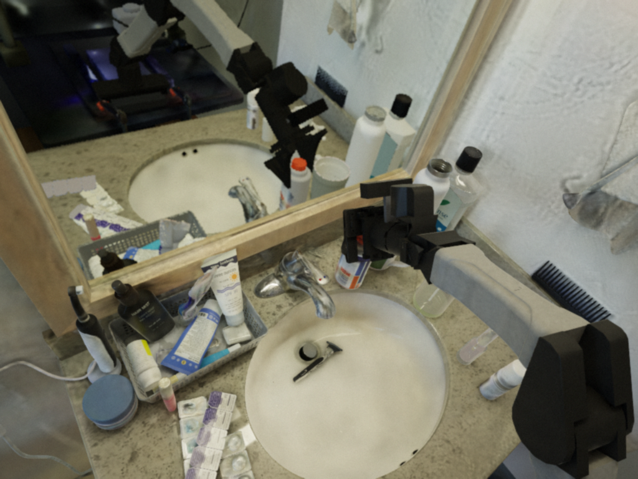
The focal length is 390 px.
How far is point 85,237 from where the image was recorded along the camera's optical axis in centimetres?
52.5

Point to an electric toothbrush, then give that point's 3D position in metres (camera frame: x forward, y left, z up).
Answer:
(106, 363), at (0.619, 0.340, -0.199)

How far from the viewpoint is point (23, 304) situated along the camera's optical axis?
0.549 metres

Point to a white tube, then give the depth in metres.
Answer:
(226, 273), 0.709 metres

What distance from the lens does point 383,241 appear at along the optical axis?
25.83 inches

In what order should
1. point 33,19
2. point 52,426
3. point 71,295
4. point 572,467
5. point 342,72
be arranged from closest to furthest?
1. point 33,19
2. point 572,467
3. point 71,295
4. point 342,72
5. point 52,426

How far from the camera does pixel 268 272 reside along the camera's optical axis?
2.788 ft

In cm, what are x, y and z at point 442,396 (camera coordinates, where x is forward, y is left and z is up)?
(77.1, -24.6, -31.3)

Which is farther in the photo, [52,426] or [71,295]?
[52,426]

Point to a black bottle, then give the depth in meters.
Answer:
(146, 319), 0.646 meters

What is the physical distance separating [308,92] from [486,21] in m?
0.377

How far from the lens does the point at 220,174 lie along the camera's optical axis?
0.589 m

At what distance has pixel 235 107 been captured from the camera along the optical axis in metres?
0.519

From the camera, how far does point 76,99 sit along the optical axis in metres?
0.396

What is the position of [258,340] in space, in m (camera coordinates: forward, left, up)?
(0.707, 0.111, -0.185)

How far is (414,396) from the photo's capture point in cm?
82.6

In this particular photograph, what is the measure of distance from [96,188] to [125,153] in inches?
2.32

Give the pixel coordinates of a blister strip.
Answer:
(230, 470)

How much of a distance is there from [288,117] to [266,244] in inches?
10.89

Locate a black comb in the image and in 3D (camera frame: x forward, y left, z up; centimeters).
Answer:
[538,279], at (86.1, -48.7, -8.8)

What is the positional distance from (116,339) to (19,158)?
359 mm

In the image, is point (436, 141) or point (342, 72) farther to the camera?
point (436, 141)
